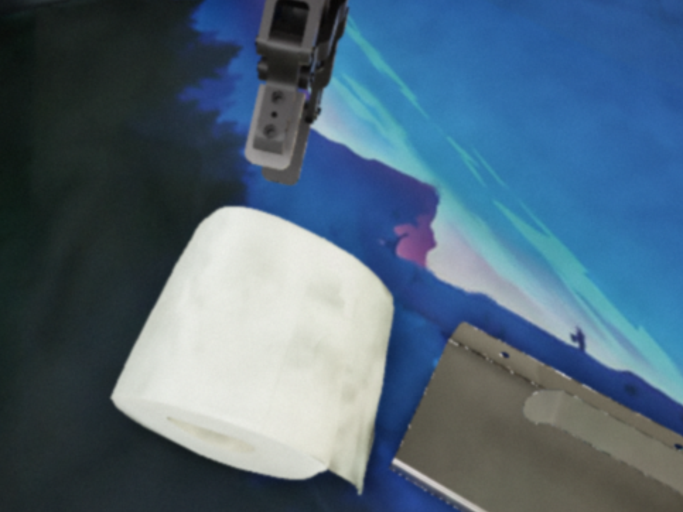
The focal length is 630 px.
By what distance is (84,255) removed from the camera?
0.407 m

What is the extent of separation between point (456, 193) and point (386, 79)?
0.121 metres

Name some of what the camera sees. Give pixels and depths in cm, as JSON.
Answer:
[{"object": "metal bracket", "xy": [523, 466], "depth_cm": 37.6}, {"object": "white toilet paper", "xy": [311, 320], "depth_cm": 31.7}]

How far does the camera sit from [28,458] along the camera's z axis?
0.342 meters

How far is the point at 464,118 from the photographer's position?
515 mm

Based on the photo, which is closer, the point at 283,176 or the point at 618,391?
the point at 283,176

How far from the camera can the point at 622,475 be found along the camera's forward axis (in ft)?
1.258

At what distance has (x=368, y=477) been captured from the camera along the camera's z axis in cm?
36.4

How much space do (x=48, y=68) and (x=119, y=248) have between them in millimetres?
180

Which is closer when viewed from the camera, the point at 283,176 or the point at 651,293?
the point at 283,176

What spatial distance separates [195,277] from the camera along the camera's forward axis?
0.316 m

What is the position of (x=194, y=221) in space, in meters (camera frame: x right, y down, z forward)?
(-0.103, -0.024, 0.432)

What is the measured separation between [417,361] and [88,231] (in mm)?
235

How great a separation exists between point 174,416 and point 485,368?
0.660 feet

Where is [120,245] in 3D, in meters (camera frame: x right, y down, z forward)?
(-0.149, -0.007, 0.415)

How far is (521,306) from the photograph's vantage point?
43.4cm

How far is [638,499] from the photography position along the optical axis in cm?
37.7
